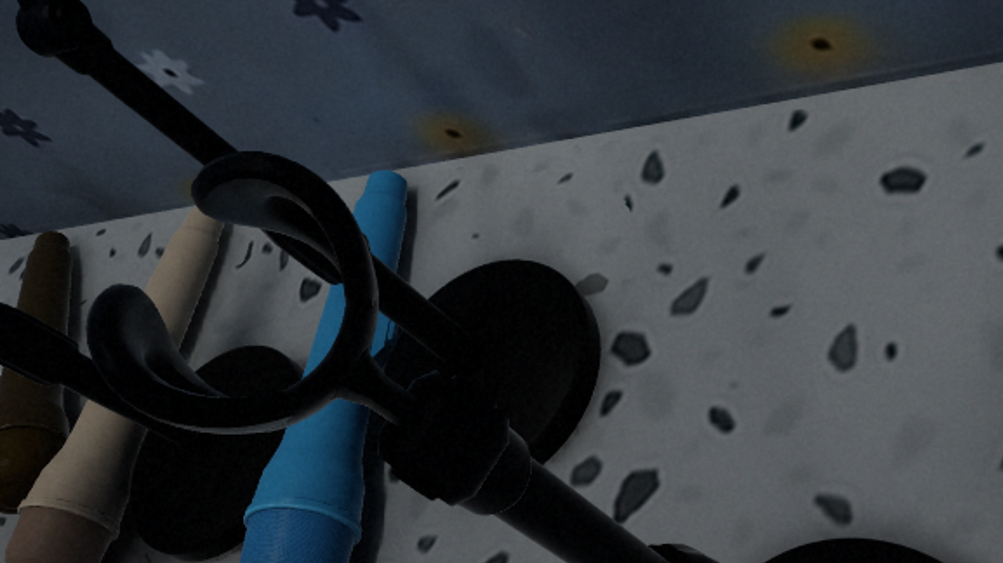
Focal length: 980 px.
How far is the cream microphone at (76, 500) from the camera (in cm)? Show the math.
True size ≈ 4.8 cm
Edge pixels: (38, 477), (119, 527)
Apparent size = sqrt((119 - 38)^2 + (527 - 477)^2) = 95 px
Depth = focal length * true size / apparent size = 980 * 4.8 / 95 = 49.5 cm
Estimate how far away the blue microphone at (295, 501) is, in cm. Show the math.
True size ≈ 4.6 cm
Edge pixels: (254, 497), (361, 509)
Apparent size = sqrt((361 - 254)^2 + (509 - 497)^2) = 108 px
Depth = focal length * true size / apparent size = 980 * 4.6 / 108 = 41.7 cm
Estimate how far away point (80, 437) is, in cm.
52.2
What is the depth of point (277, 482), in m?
0.42
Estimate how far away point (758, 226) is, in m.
0.43
